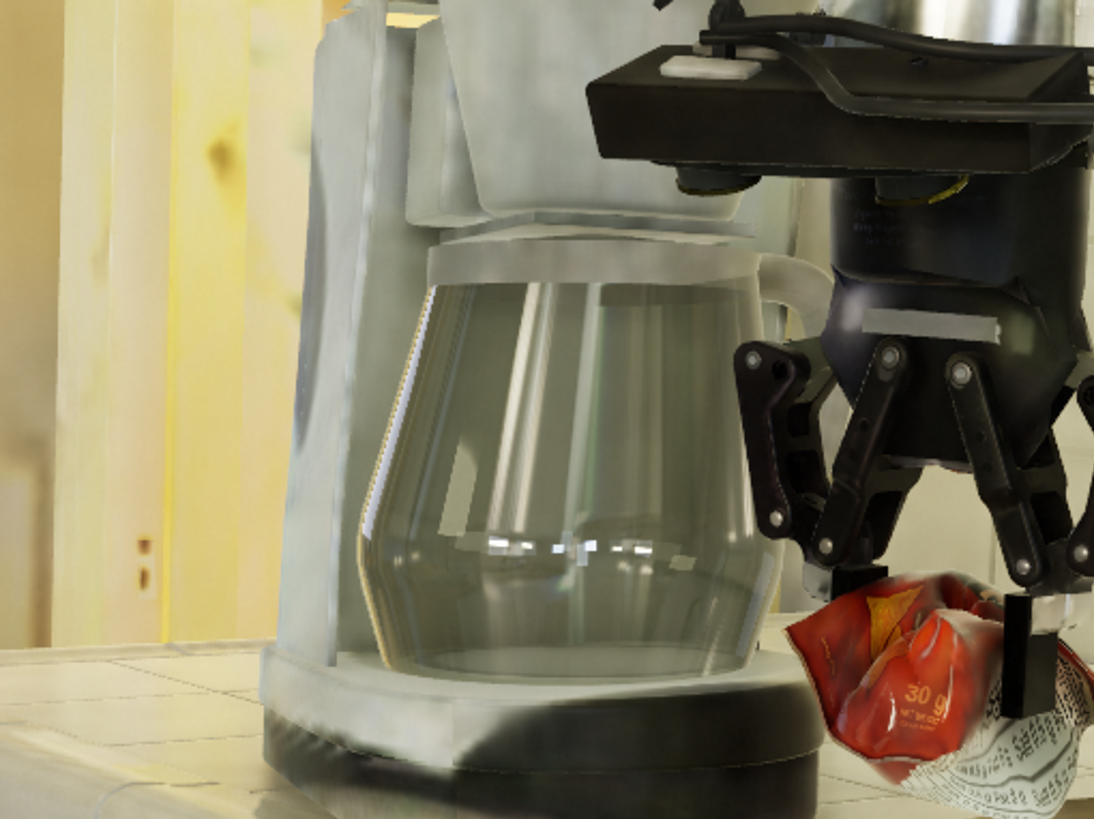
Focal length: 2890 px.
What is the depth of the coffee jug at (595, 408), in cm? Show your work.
Real span ≈ 15.2 cm
Edges: (545, 686), (627, 236)
Apparent span = √((627 - 545)² + (686 - 236)²) = 457 px
Distance = focal length × real span / apparent span = 2890 × 15.2 / 457 = 96.1 cm
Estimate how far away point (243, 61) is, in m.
2.348
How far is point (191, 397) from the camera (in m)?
2.359
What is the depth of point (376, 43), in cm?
99.3
